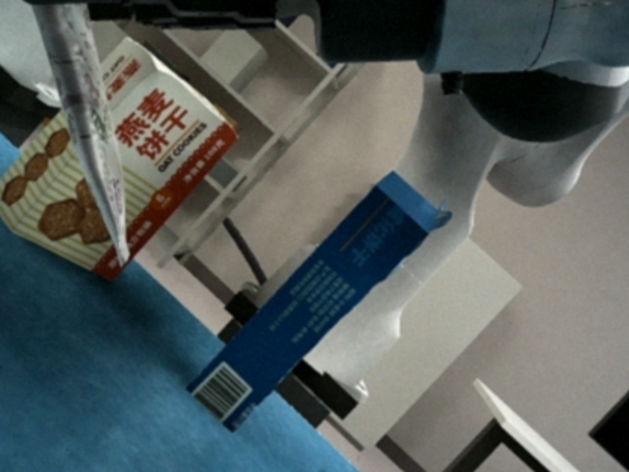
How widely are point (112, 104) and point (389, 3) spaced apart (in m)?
0.25

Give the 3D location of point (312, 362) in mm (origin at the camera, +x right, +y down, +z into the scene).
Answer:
(-2, 130, 798)

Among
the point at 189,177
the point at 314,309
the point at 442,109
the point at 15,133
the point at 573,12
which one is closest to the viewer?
the point at 573,12

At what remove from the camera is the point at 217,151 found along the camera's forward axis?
582 mm

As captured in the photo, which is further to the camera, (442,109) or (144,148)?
(442,109)

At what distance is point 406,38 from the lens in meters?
0.33

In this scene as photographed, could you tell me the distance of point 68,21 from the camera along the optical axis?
0.33m

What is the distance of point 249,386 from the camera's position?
0.52m

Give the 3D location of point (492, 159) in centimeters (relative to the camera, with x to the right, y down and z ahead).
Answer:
(18.1, -7.8, 79.0)

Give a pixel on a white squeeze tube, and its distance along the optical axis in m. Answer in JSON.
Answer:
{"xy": [89, 125], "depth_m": 0.331}

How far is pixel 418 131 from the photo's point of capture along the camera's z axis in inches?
32.11

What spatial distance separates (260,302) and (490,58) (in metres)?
0.54

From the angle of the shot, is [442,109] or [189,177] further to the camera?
[442,109]

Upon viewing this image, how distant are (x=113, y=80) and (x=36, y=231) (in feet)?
0.38

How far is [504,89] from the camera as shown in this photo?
0.45 m

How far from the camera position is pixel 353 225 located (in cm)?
51.3

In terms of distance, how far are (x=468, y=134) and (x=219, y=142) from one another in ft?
0.98

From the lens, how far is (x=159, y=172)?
56.5 cm
